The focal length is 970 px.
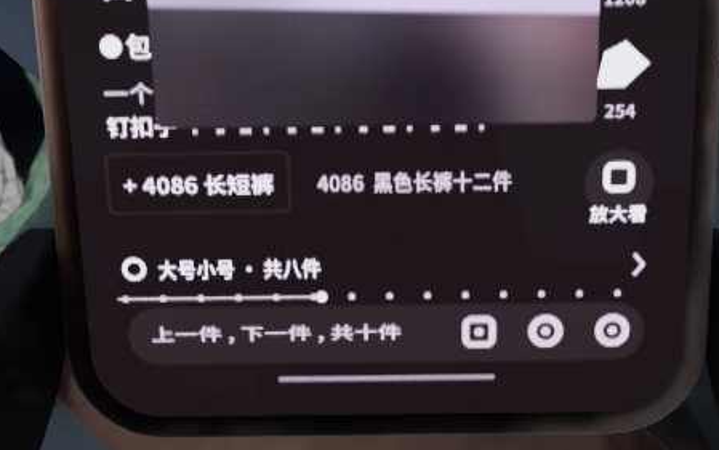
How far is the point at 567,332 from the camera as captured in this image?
0.407 feet

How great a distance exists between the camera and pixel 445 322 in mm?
125

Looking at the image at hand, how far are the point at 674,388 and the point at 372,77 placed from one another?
56 mm

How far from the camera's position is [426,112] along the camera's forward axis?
4.62 inches

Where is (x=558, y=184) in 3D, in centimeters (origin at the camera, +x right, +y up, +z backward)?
(2.5, 0.5, -11.9)

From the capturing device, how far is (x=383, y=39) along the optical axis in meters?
0.115

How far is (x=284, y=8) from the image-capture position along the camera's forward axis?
0.377 feet

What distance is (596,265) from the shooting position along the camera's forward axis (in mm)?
121

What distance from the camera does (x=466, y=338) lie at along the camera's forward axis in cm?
12.5

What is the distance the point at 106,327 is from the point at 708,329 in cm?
7.7

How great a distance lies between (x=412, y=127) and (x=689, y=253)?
0.125 feet

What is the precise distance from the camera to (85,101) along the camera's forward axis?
0.119 m

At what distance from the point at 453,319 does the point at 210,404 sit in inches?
1.33

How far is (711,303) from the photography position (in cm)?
12.2

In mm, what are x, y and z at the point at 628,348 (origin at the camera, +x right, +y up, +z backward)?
(35, -16, -124)

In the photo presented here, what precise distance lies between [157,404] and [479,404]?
0.042 metres

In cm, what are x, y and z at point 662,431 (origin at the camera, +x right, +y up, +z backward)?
(36.3, -24.7, -116.0)

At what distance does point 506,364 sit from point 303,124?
0.133 ft
